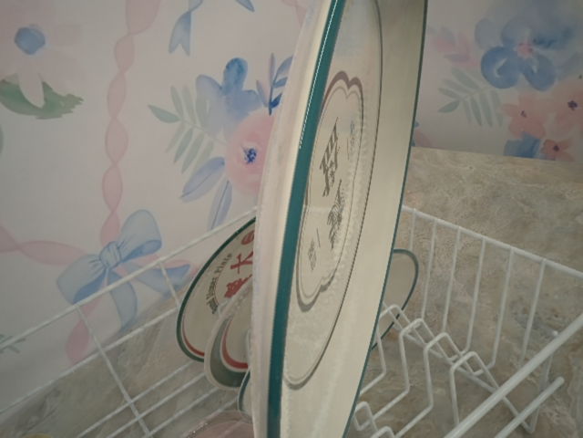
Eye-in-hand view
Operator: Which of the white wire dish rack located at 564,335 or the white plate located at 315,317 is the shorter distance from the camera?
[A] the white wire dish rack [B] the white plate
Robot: [B]
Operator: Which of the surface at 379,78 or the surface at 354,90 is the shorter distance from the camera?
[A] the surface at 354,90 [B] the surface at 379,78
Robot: [A]
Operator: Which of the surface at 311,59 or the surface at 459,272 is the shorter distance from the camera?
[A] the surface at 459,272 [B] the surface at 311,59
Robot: [B]
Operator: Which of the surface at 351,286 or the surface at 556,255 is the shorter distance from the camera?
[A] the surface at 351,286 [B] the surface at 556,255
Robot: [A]
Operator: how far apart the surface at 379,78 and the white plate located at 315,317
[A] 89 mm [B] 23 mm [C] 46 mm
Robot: [A]
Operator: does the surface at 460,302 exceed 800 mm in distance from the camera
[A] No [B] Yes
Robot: [A]
